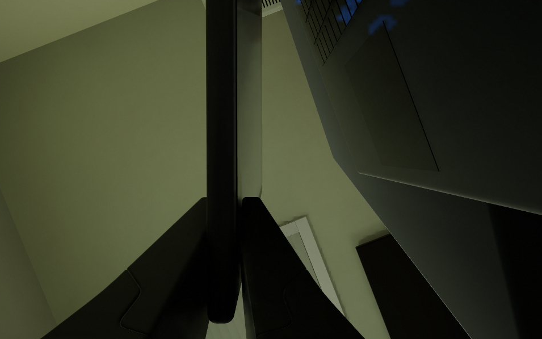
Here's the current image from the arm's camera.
Operator: Can you measure the surface at [386, 57] to the surface at [264, 285]?
Robot: 166 millimeters
Operator: How far does the surface at [211, 300] lie from the point of view of this shot?
Robot: 100 millimeters
Operator: The surface at [469, 181] or the surface at [386, 57]: which one is farther away from the camera?
Robot: the surface at [386, 57]
Operator: How much further away from here is the surface at [445, 25] than the surface at [264, 285]?
Robot: 70 millimeters
Operator: At what distance from the camera does the surface at [347, 22] appear?
Robot: 271 millimeters
Operator: Let me know the depth of the surface at [472, 218].
Robot: 243 millimeters
